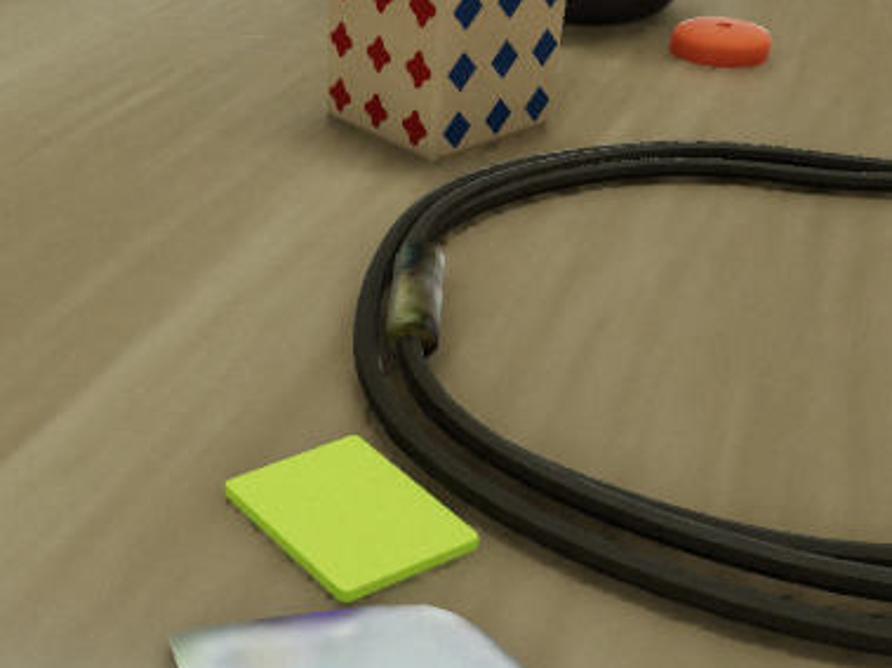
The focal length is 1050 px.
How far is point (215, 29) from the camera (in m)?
0.45
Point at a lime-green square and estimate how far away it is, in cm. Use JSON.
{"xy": [358, 535], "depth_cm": 19.6}
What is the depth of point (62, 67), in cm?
41.5
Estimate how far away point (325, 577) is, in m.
0.19
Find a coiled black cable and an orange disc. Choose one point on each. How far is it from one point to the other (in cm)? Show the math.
Coiled black cable: pixel (526, 179), depth ≈ 31.5 cm
Orange disc: pixel (719, 48), depth ≈ 40.8 cm
Gap in the image plane ≈ 12.0 cm
Depth gap = 40.8 - 31.5 = 9.3 cm
Distance = √(gap in the image plane² + depth gap²) = √(12.0² + 9.3²) = 15.2 cm
